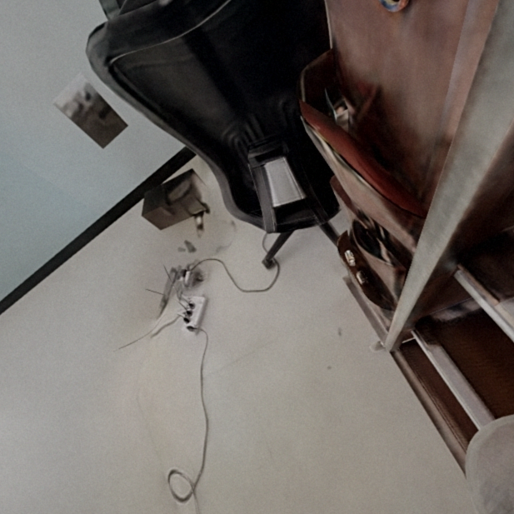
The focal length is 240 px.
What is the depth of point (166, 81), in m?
0.518
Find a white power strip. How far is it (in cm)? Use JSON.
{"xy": [193, 316], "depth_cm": 135.0}
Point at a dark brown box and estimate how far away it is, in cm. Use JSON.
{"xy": [177, 201], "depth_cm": 159.5}
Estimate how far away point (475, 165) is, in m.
0.130
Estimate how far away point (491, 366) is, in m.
0.412
